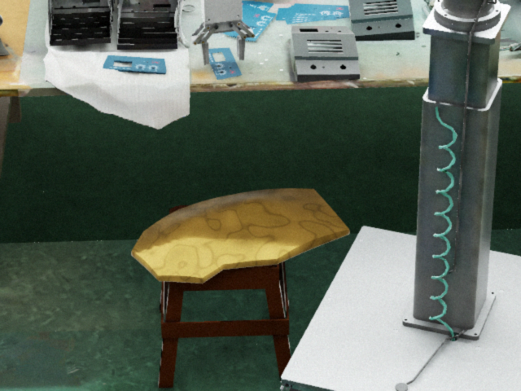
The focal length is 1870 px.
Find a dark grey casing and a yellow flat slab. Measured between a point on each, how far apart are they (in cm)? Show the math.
Dark grey casing: pixel (316, 59), depth ≈ 440.3 cm
Yellow flat slab: pixel (274, 217), depth ≈ 454.9 cm
Offset in the image plane ≈ 38.6 cm
Depth offset = 454.9 − 440.3 = 14.6 cm
Distance = √(offset in the image plane² + depth offset²) = √(38.6² + 14.6²) = 41.3 cm
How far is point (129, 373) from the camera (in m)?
4.69
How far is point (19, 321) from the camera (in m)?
4.87
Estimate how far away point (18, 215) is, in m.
5.27
